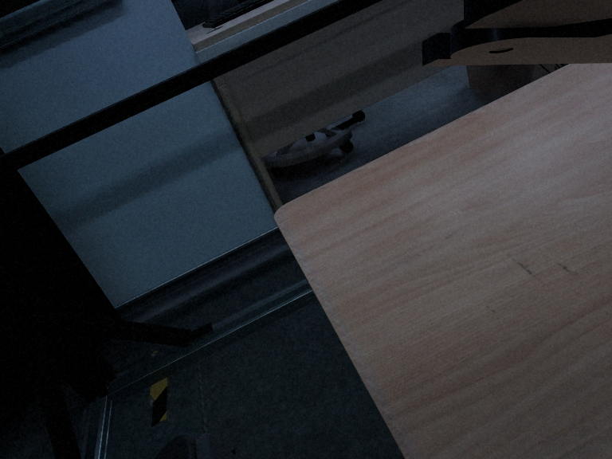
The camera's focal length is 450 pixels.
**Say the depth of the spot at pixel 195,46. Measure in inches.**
51.5 inches

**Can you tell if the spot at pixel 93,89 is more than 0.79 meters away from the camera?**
yes

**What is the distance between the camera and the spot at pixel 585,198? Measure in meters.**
0.379 meters

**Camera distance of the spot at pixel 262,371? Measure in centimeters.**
119.4 centimeters

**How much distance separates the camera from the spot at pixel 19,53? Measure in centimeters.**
121.2 centimeters

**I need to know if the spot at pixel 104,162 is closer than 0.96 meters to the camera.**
no

